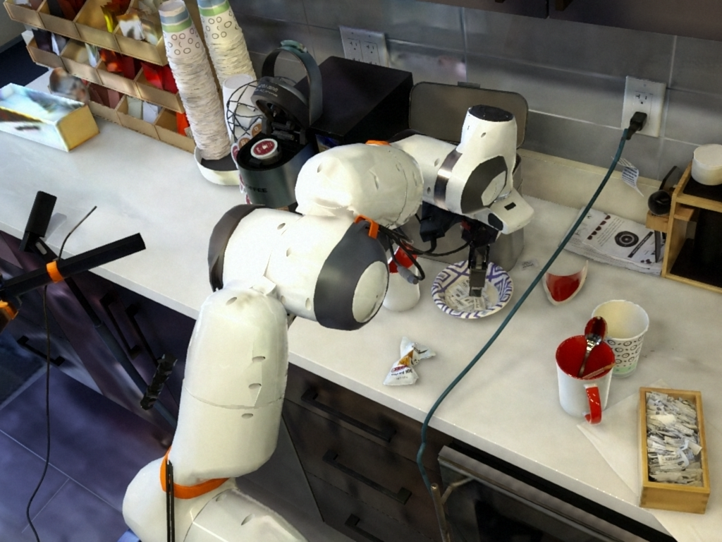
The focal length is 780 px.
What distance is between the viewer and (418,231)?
155.9 cm

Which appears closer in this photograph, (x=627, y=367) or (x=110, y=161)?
(x=627, y=367)

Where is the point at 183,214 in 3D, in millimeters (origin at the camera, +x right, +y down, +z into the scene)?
(-419, -134, 1852)

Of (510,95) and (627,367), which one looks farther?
(510,95)

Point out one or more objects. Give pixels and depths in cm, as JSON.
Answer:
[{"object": "cabinet drawer", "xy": [359, 514], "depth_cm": 186.4}, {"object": "blue patterned bowl", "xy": [496, 291], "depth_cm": 150.1}, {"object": "crumpled white wrapper", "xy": [412, 349], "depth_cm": 140.2}, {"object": "white tray", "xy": [218, 172], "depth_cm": 186.7}]

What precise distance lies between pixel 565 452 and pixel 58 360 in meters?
1.797

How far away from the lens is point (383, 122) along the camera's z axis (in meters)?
1.480

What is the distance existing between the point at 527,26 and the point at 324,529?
1422 millimetres

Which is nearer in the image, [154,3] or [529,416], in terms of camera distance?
[529,416]

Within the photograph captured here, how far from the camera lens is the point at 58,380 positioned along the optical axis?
2.737 meters

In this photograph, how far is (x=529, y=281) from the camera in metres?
1.510

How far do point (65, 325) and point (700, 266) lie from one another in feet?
5.526

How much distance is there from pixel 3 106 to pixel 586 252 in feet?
5.579

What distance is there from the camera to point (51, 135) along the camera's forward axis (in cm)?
213.4

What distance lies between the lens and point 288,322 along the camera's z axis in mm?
871

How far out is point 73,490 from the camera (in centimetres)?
238.9

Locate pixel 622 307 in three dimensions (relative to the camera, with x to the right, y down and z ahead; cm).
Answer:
(43.2, 6.0, 129.6)

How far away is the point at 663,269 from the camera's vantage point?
1.448 m
